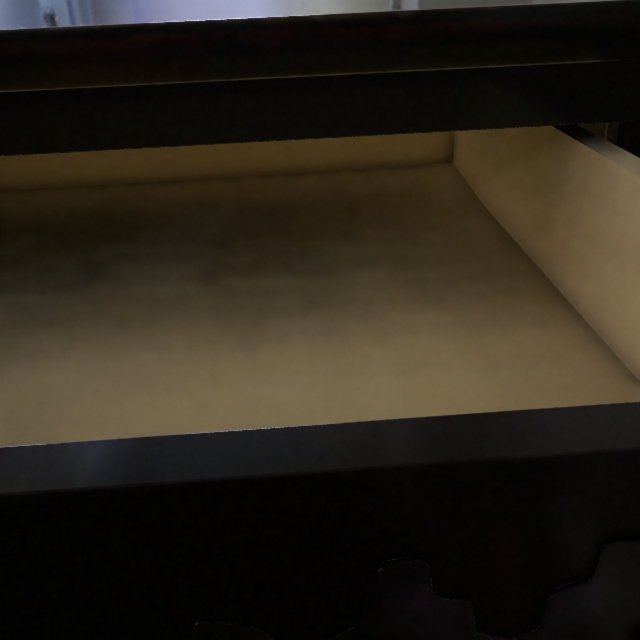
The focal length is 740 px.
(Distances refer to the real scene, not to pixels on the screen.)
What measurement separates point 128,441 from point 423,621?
0.05 metres

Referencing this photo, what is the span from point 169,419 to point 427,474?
158 mm

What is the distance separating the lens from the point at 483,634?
116mm

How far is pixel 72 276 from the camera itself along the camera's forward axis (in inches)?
14.34

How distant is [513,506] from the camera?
0.349 feet

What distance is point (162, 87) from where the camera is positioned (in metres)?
0.27

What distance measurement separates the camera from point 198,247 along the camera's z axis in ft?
1.29

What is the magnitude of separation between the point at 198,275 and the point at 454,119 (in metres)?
0.14

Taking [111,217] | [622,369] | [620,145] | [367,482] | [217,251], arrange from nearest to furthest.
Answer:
[367,482]
[622,369]
[620,145]
[217,251]
[111,217]

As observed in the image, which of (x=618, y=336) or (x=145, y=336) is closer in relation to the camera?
(x=618, y=336)

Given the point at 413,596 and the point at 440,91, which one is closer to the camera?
the point at 413,596

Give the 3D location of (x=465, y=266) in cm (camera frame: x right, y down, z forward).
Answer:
(7.0, -2.6, 35.5)

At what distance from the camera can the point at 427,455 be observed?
104 mm

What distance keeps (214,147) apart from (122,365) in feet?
0.87

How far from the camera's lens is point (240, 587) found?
0.11m

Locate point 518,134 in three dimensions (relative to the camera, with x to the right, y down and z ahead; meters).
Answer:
(0.098, -0.092, 0.367)

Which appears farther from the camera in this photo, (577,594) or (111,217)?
(111,217)

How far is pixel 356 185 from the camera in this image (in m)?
0.49

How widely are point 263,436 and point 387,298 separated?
0.22 metres

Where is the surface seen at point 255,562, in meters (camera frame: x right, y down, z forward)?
(-0.009, 0.035, 0.108)

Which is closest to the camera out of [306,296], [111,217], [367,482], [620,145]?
[367,482]

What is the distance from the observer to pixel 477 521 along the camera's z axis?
0.11 meters

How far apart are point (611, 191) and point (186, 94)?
158 mm
